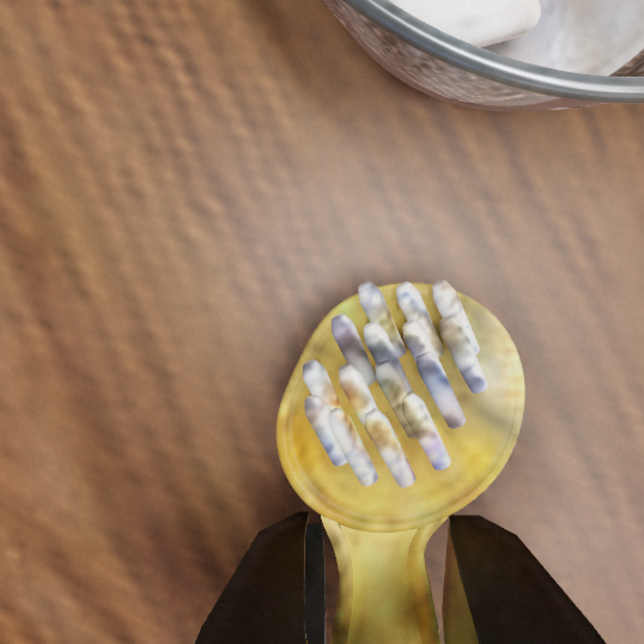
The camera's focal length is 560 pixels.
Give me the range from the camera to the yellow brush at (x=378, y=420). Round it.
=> 4 inches
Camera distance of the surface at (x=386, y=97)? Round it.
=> 5 inches
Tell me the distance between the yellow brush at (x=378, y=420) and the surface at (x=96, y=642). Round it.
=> 4 inches
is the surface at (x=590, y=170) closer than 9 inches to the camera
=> yep
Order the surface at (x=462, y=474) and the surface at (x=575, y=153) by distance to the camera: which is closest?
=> the surface at (x=462, y=474)
